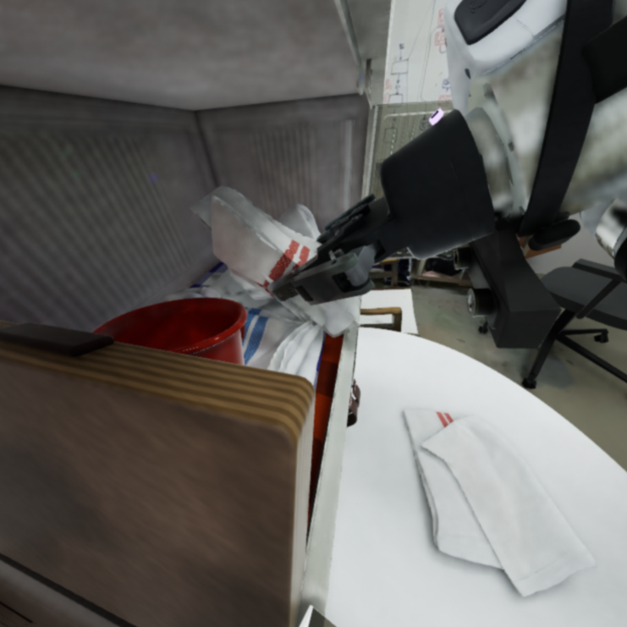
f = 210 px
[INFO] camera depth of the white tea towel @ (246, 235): 17.4 cm
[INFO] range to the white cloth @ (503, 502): 34.9 cm
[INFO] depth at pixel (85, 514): 9.7 cm
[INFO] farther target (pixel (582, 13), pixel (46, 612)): pixel (46, 612)
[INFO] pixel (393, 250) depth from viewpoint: 13.6 cm
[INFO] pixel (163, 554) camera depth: 9.0 cm
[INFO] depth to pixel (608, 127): 7.6 cm
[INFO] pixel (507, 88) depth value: 8.6 cm
